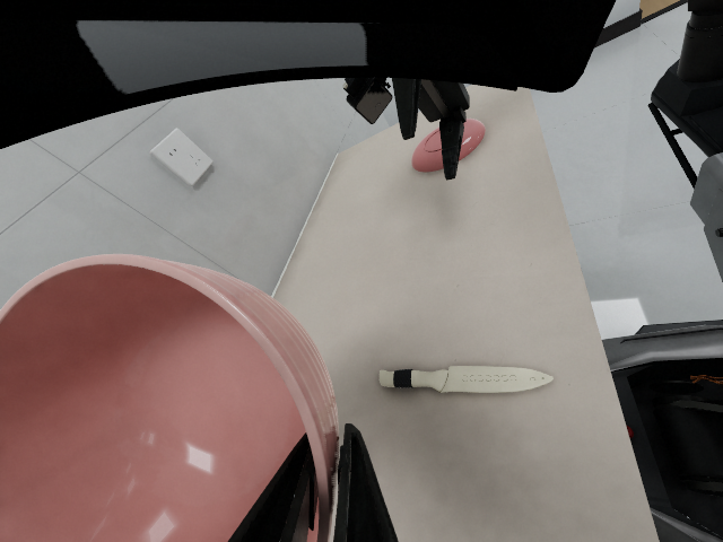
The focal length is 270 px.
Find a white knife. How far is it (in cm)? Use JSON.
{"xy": [528, 381], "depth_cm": 28.6}
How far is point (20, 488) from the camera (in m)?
0.115
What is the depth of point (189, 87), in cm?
1.3
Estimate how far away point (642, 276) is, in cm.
96.5
